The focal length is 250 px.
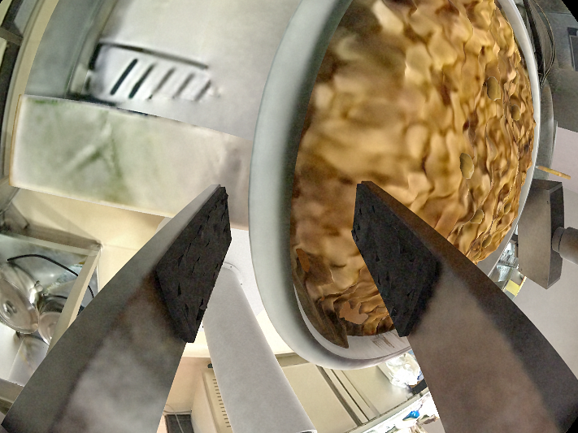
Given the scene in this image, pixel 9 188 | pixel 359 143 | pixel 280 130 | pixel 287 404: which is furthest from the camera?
pixel 9 188

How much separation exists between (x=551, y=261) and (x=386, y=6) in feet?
1.363

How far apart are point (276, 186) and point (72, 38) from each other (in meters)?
0.217

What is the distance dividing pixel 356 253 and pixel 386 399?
1848 millimetres

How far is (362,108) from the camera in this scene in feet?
0.340

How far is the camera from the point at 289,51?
0.214 feet

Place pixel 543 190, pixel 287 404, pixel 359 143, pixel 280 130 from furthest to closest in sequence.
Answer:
pixel 287 404 > pixel 543 190 > pixel 359 143 > pixel 280 130

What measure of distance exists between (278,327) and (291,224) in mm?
54

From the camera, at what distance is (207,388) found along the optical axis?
1058 millimetres

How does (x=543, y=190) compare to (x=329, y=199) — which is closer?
(x=329, y=199)

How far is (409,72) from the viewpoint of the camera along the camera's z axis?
9.1 cm

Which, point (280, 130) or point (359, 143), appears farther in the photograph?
point (359, 143)

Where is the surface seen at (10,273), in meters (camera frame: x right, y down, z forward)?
(-1.133, 0.229, 0.506)

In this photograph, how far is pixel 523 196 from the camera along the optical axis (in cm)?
22.7

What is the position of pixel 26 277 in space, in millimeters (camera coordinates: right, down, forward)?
(-1094, 252, 572)

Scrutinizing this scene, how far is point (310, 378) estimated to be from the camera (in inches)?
54.45

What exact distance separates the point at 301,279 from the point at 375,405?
5.727ft

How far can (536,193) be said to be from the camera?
228mm

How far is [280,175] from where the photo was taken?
8.2 cm

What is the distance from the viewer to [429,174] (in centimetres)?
11.5

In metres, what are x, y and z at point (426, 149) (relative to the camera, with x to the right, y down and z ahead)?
(0.070, -0.034, 0.108)

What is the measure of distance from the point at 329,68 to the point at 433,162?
73 millimetres

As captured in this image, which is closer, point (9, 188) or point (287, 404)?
point (287, 404)
